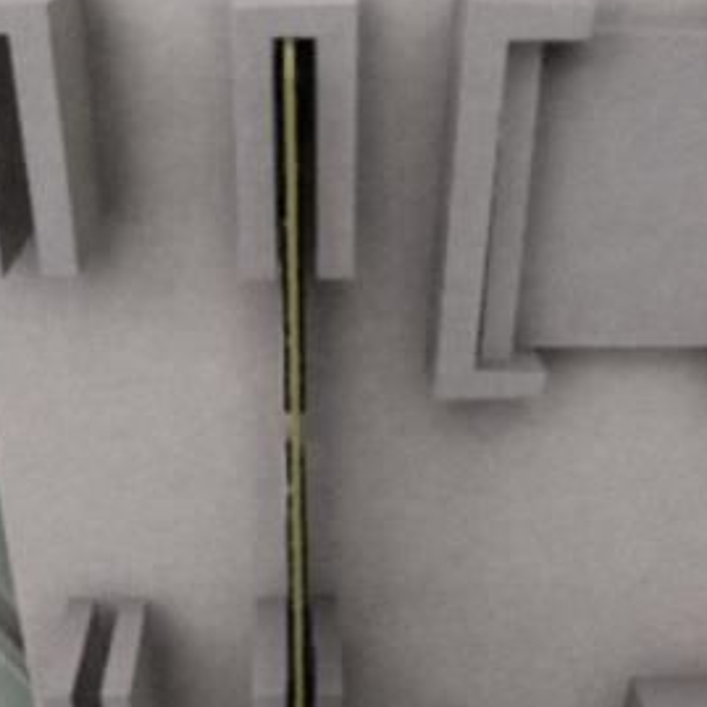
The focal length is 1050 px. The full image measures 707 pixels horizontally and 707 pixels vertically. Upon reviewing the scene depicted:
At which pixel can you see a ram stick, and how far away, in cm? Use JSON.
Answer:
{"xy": [298, 626], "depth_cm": 15.8}

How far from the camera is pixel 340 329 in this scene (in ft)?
0.56

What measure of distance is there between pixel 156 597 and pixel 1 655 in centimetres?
3.9

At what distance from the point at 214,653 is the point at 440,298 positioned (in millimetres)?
89

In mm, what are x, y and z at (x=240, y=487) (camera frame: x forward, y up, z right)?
(183, -24, -20)

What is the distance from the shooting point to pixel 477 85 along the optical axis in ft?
0.46

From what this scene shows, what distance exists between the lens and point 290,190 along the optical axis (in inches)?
5.01

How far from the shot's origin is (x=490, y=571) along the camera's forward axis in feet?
0.64

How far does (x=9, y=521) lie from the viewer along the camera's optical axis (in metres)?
0.18

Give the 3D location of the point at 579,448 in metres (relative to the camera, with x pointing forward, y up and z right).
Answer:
(0.183, -0.017, 0.039)

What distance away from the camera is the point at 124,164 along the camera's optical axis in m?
0.16

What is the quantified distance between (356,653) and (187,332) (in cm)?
7.5

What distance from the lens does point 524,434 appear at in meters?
0.18

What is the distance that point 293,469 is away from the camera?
145 millimetres
